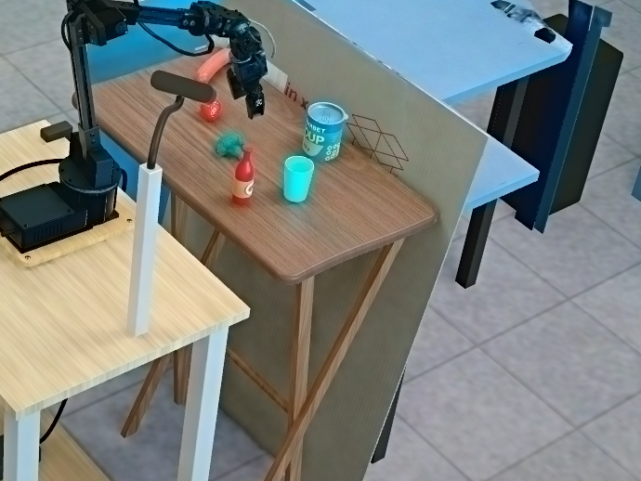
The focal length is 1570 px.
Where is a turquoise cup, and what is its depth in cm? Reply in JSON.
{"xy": [294, 168], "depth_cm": 263.6}
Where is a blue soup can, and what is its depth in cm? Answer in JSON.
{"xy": [320, 135], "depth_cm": 270.2}
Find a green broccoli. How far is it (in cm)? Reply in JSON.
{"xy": [228, 147], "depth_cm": 270.5}
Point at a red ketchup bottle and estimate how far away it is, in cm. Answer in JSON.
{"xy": [242, 176], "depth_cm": 256.8}
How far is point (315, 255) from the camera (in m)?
2.53
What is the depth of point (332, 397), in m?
2.97
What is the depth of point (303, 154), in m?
2.74
